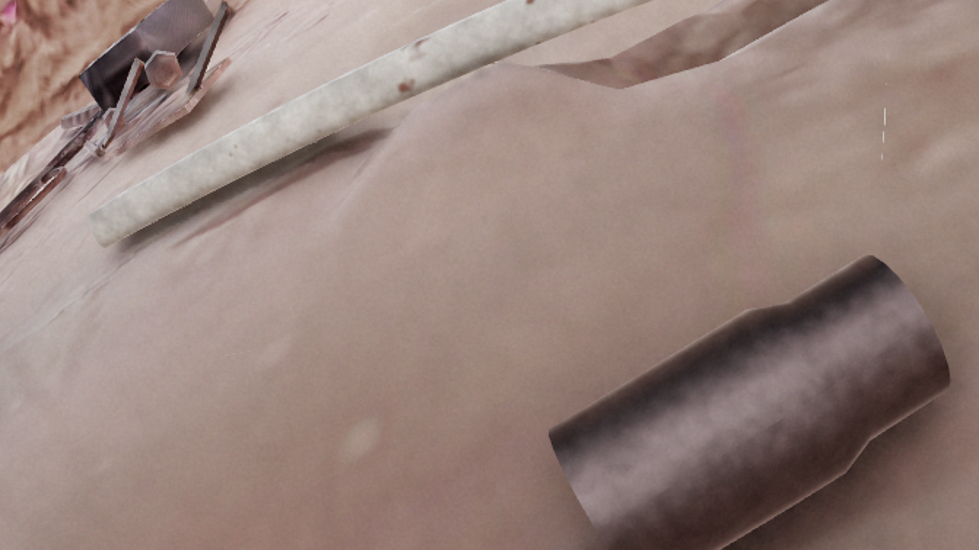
What's the span of the steel socket at [689, 492] along its longest direction? Report lengths in inches. Number only.
=> 1.5
how far is the black box at [164, 50] from the steel socket at [689, 492] in real life
Report lengths in inches. Number only.
=> 23.7
teleop here, will the steel socket at [689, 492] fit between the pads at 2 in open?
=> yes
What is the distance between the camera and the black box at [164, 50]? Report lengths in inches. Number only.
=> 21.9
